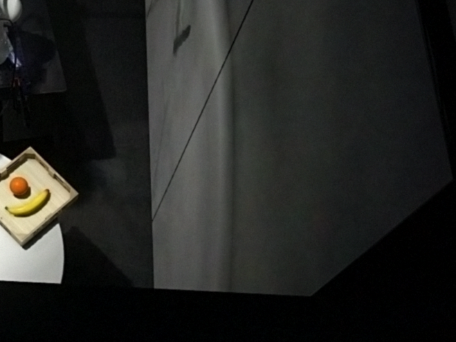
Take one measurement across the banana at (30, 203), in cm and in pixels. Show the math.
True size ≈ 15.8 cm
Edges: (10, 212), (47, 196)
Size in the image = sqrt((47 - 10)^2 + (212 - 196)^2) = 40 px
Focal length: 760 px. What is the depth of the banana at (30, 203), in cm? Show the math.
Distance = focal length * true size / size in the image = 760 * 15.8 / 40 = 300.2 cm
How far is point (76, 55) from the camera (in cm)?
422.1
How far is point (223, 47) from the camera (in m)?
2.58
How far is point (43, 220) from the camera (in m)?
3.00
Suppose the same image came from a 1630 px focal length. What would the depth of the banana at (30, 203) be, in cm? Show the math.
Distance = focal length * true size / size in the image = 1630 * 15.8 / 40 = 643.9 cm
